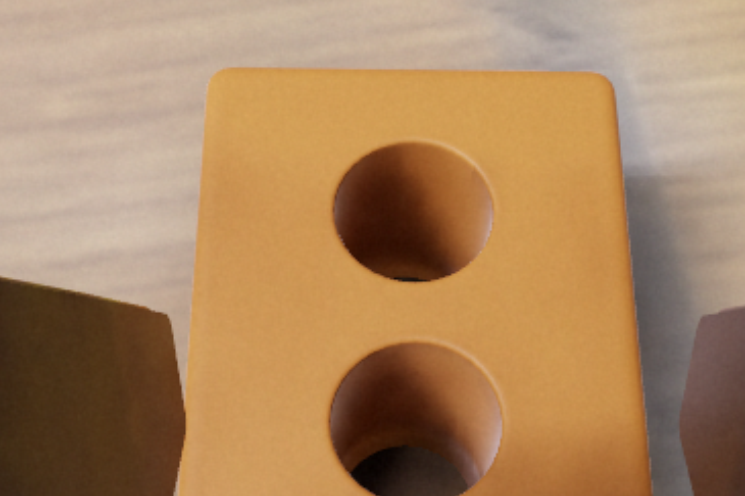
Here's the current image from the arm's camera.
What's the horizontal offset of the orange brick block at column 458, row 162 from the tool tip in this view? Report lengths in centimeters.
Right 0.5 cm.
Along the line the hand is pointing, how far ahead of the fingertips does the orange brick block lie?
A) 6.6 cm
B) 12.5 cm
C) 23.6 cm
A) 6.6 cm
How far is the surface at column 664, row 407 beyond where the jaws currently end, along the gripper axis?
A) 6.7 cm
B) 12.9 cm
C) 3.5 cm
A) 6.7 cm
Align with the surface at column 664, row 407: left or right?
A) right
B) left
A) right
